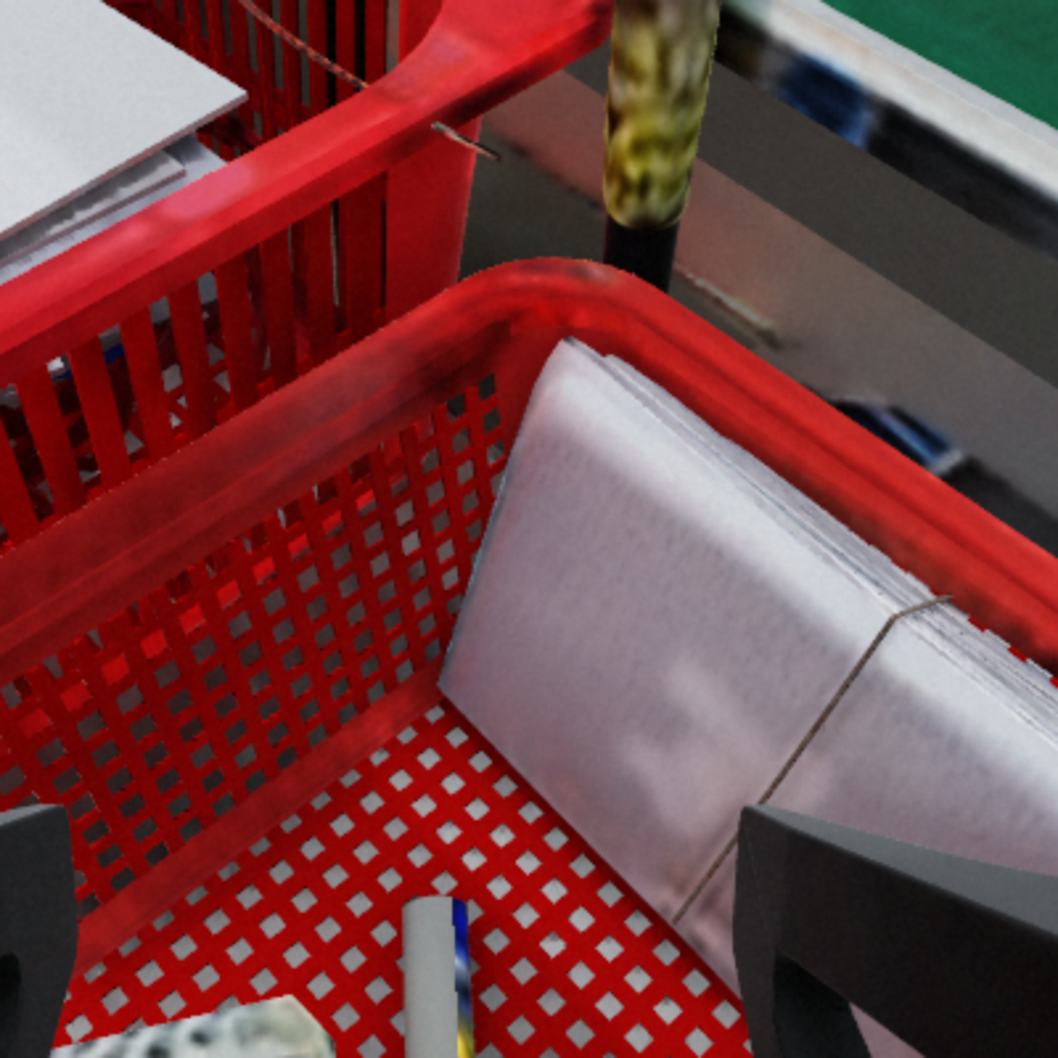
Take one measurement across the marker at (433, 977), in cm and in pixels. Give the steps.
Real size ≈ 1.2 cm
Endpoints: (404, 978), (470, 976)
Size in the image = √((470 - 404)² + (978 - 976)²) = 66 px
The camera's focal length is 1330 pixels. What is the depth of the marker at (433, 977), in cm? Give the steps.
Depth = focal length × real size / size in the image = 1330 × 1.2 / 66 = 24.2 cm
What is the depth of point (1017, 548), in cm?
22.1
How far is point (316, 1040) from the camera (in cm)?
25.6
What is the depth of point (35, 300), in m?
0.194
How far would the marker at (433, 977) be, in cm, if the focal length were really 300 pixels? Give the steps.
Depth = focal length × real size / size in the image = 300 × 1.2 / 66 = 5.5 cm
